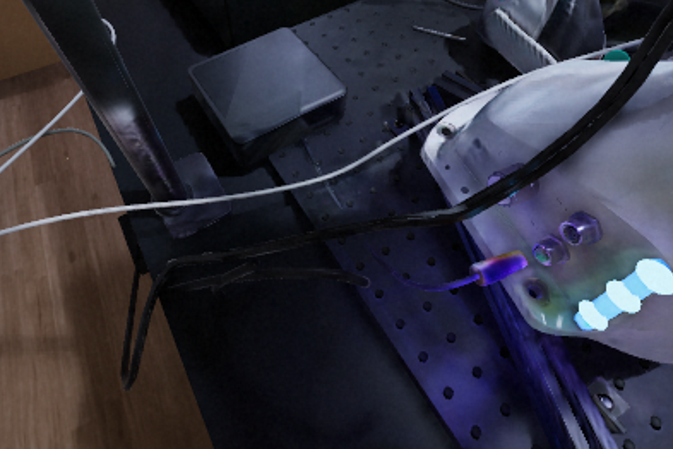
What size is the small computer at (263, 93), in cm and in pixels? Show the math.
True span ≈ 12.2 cm
Edge pixels: (210, 120), (324, 63)
Span in the image = √((324 - 210)² + (120 - 63)²) = 127 px
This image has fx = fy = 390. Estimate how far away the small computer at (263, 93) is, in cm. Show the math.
Depth = focal length · true span / span in the image = 390 · 12.2 / 127 = 37.5 cm
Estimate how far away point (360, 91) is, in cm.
40.9
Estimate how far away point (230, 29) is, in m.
0.43
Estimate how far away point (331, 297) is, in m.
0.31
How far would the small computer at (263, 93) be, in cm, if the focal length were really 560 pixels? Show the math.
Depth = focal length · true span / span in the image = 560 · 12.2 / 127 = 53.8 cm
